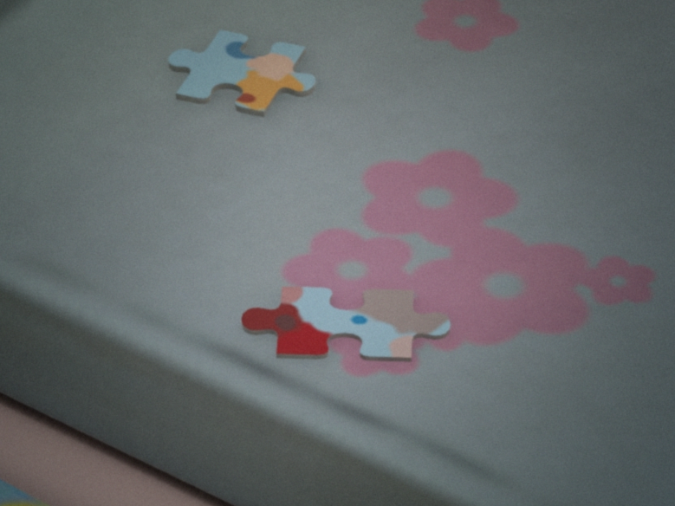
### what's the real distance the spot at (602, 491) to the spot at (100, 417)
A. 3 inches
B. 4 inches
B

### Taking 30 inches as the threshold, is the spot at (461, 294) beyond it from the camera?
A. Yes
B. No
B

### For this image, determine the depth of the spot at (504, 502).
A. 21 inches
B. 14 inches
A

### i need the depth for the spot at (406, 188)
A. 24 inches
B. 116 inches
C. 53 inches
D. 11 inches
A

